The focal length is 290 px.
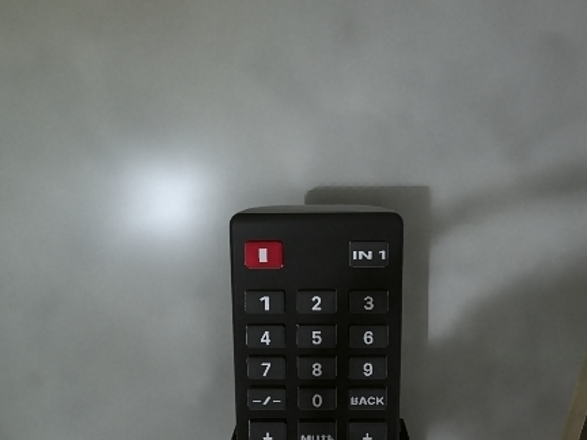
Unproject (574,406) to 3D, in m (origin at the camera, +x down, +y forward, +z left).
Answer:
(0.076, 0.113, -0.116)

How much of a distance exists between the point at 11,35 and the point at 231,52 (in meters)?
0.075

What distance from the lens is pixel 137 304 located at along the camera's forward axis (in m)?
0.120

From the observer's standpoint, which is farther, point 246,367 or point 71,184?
point 71,184

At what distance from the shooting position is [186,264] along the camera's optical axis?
0.115m

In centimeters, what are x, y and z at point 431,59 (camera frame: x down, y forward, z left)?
(-5.8, 9.4, -5.0)

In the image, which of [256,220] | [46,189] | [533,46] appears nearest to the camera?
[256,220]

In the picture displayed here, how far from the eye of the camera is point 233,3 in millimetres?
97

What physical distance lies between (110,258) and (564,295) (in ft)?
0.573

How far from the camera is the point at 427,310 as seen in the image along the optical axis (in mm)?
111

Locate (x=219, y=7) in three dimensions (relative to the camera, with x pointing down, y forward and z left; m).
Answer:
(-0.074, 0.098, 0.025)

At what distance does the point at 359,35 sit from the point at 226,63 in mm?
48

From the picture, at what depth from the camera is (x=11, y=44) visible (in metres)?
0.106

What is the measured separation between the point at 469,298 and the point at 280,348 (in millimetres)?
80

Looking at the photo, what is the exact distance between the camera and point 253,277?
0.071 metres

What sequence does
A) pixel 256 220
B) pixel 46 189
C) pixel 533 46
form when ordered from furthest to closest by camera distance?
pixel 46 189 → pixel 533 46 → pixel 256 220

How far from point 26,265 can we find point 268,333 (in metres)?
0.105

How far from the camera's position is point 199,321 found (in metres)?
0.119

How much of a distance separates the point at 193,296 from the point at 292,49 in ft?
0.322

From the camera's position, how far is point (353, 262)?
6.7cm

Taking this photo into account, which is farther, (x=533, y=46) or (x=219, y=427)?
(x=219, y=427)

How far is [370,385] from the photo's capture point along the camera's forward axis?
73 mm

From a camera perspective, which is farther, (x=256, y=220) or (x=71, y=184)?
(x=71, y=184)
